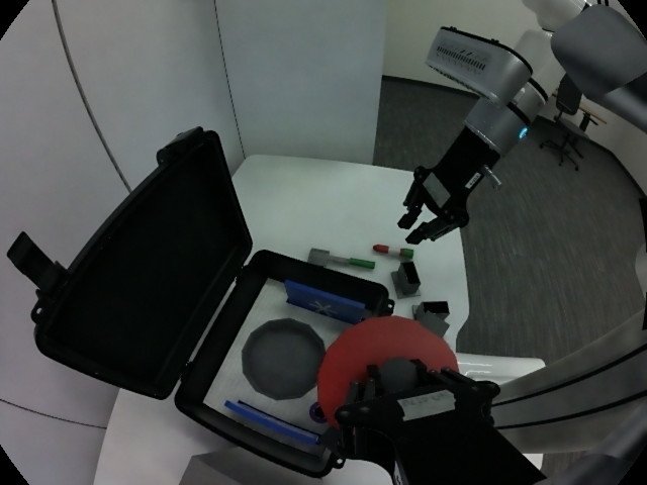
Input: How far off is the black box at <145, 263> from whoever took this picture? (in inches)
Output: Approximately 9.3in.
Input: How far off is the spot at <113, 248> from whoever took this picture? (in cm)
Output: Close to 19.2cm.
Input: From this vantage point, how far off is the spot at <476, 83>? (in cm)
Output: Its depth is about 13.1cm.
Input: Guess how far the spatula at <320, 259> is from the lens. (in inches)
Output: Approximately 20.0in.
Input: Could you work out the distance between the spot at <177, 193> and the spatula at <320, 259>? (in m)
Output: About 0.308m.
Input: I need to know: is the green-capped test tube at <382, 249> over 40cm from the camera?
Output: yes
